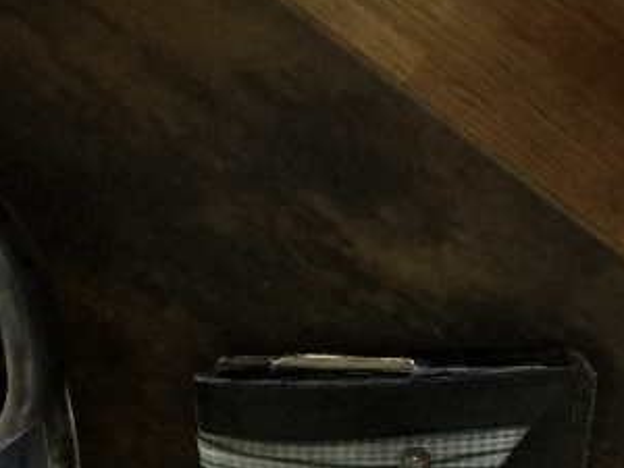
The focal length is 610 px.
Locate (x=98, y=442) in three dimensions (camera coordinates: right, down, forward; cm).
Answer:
(-6.6, 6.9, 20.9)

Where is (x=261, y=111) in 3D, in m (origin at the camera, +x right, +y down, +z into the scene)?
(-0.012, -0.033, 0.187)

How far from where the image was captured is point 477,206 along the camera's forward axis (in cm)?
17.8

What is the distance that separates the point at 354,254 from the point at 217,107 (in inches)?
2.22

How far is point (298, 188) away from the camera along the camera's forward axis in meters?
0.187

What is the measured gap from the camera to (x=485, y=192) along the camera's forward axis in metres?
0.177

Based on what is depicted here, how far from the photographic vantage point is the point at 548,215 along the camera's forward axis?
17.4 cm

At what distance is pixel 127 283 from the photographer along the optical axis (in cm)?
20.1

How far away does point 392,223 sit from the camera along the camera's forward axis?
183 millimetres

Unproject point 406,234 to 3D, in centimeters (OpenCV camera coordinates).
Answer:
(3.0, 0.1, 18.3)

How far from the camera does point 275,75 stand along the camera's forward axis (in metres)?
0.185

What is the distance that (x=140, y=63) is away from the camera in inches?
7.56

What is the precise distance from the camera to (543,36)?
2.843 feet
